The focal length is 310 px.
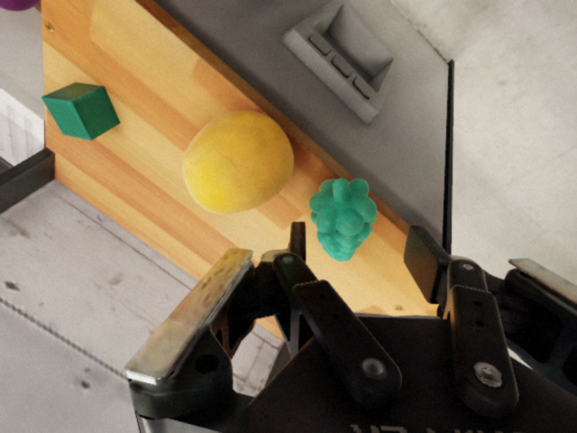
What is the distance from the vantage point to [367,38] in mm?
378

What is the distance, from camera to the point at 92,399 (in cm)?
28.3

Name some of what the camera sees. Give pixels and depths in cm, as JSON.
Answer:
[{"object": "yellow ball", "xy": [218, 157], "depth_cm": 15.9}, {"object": "green cube", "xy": [63, 104], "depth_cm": 21.5}, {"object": "green toy grapes", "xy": [336, 216], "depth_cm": 17.9}]

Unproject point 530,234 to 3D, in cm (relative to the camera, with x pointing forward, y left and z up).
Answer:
(81.5, -62.6, -4.5)

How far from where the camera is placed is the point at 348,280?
276 millimetres

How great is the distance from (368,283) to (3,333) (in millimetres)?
316

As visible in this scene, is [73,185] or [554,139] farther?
[554,139]

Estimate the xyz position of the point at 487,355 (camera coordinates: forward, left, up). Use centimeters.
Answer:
(7.5, -4.7, -3.3)

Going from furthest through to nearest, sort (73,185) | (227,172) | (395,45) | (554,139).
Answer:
(554,139) → (395,45) → (73,185) → (227,172)

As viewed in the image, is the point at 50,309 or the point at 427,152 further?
the point at 427,152

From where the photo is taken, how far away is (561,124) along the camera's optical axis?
0.634 m

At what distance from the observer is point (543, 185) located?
28.52 inches

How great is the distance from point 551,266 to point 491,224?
20.9cm

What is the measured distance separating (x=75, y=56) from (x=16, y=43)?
6.12 inches

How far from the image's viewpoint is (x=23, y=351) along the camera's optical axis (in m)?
0.273

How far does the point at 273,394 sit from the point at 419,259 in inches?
4.00

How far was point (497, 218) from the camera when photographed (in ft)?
2.692

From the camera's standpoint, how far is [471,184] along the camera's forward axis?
30.90 inches
